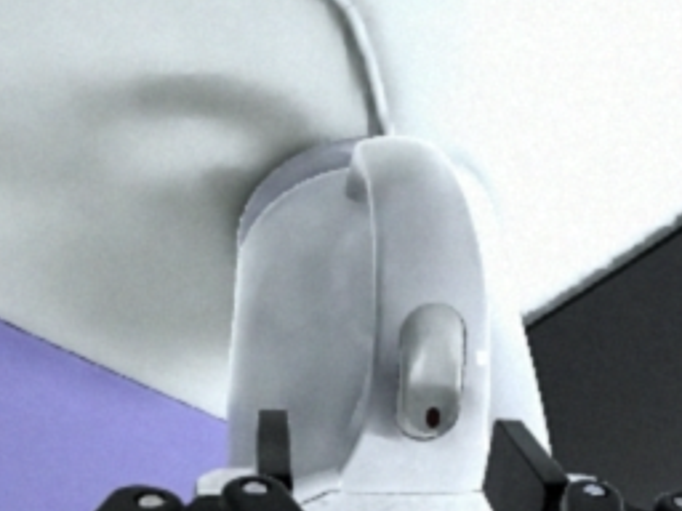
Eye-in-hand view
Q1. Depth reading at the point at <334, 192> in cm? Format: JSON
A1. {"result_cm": 29.1}

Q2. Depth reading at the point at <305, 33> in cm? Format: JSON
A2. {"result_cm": 28.9}

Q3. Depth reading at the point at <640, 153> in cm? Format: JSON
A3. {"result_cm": 33.2}

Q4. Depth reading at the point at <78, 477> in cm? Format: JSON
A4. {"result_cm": 49.7}

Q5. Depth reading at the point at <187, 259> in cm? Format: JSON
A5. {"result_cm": 36.6}

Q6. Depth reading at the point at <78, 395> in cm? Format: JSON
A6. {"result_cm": 43.2}

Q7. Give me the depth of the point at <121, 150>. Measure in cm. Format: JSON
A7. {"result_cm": 32.0}

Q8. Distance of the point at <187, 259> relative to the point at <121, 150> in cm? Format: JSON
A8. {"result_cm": 7.4}

